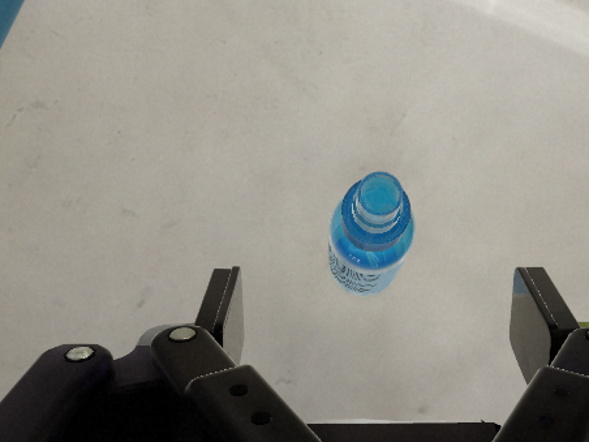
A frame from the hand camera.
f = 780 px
Compare the depth of the point at (78, 145) and the point at (201, 433). Which is farther? Return JSON.
Answer:
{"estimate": "point at (78, 145)"}
depth from camera for the point at (296, 64)
In cm, please. No need to be exact. Return JSON.
Answer:
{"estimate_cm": 37}
Can you tell how far the point at (252, 361) is from the camera, in cm? No need to be exact. Return JSON.
Answer:
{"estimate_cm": 34}
Estimate how far from the lens the point at (428, 189) is. In cm, please. No need to be exact. Return JSON.
Answer:
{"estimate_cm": 35}
Judging from the image, how far is the point at (129, 274) from the point at (296, 64), in cm? No need to be exact. Return JSON.
Answer:
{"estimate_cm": 12}
Let me check the distance from the point at (201, 433) to the point at (428, 189). In cm, please. No need to be exact. Return JSON.
Answer:
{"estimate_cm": 24}
